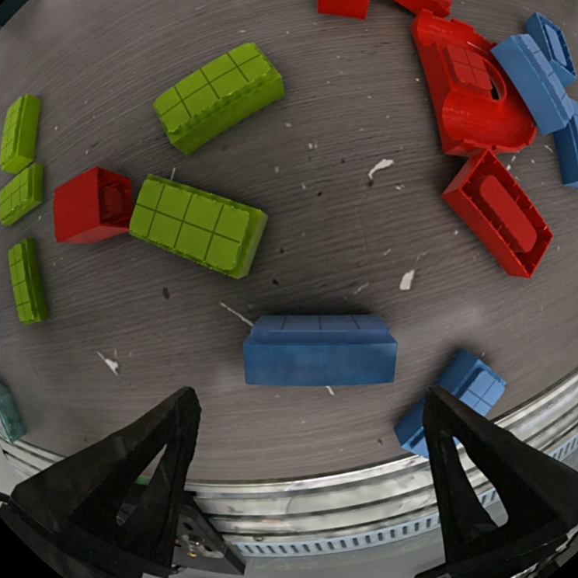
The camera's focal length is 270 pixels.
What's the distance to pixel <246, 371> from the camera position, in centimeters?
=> It's roughly 11 cm from the lens.
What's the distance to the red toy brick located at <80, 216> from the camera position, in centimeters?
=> It's roughly 11 cm from the lens.
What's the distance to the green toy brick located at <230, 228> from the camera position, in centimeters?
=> It's roughly 11 cm from the lens.
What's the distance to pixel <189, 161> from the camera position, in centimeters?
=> It's roughly 13 cm from the lens.
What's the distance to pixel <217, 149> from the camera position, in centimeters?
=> It's roughly 13 cm from the lens.
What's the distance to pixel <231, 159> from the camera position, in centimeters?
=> It's roughly 13 cm from the lens.
